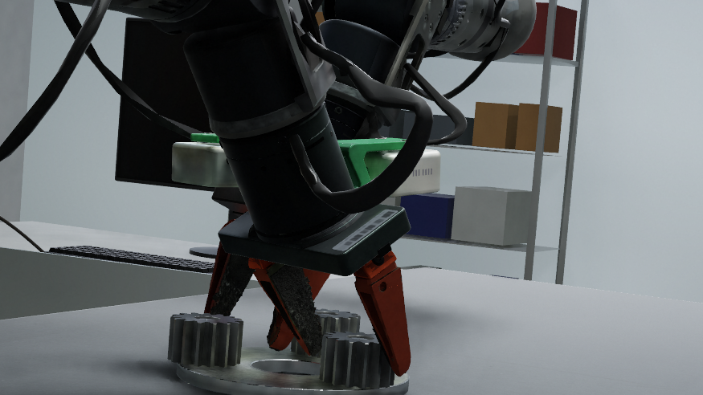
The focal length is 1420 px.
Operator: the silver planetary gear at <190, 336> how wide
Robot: approximately 4.2 centimetres
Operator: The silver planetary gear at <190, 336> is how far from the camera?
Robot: approximately 81.3 centimetres
